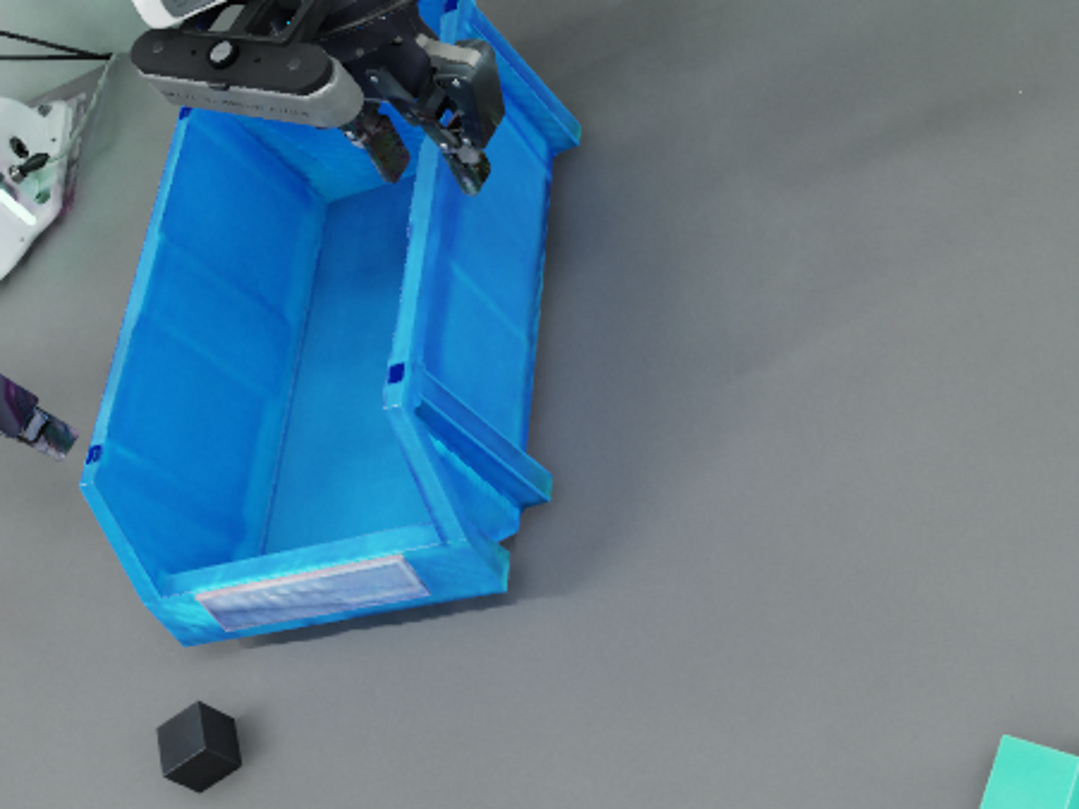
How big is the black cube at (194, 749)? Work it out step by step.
Actual span: about 5.3 cm
Opposite edges: (163, 771), (234, 723)
Span in the image = sqrt((234 - 163)^2 + (771 - 723)^2) = 86 px
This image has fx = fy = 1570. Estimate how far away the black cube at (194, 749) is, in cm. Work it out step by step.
Depth = focal length * actual span / span in the image = 1570 * 5.3 / 86 = 96.8 cm
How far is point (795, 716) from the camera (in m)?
0.78
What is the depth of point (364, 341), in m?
1.11
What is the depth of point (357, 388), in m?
1.09
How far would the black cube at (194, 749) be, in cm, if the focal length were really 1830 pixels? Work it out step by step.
Depth = focal length * actual span / span in the image = 1830 * 5.3 / 86 = 112.8 cm
